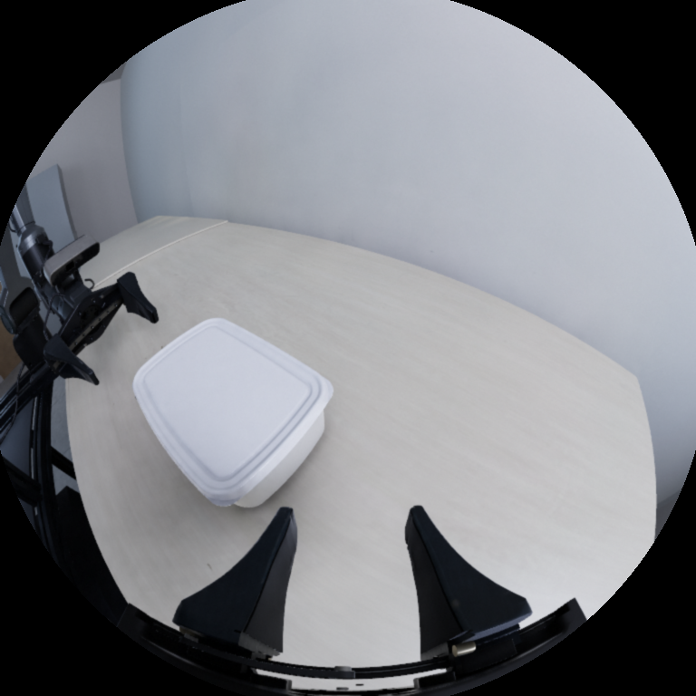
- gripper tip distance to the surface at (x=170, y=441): 0.146 m
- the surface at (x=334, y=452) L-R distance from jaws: Left 0.013 m
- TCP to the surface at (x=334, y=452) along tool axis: 0.110 m
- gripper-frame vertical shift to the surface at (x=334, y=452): Down 0.041 m
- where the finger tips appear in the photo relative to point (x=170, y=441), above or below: Below
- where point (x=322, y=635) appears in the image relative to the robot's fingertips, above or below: Below
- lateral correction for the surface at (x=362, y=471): Right
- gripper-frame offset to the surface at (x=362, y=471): Right 0.012 m; down 0.051 m; forward 0.094 m
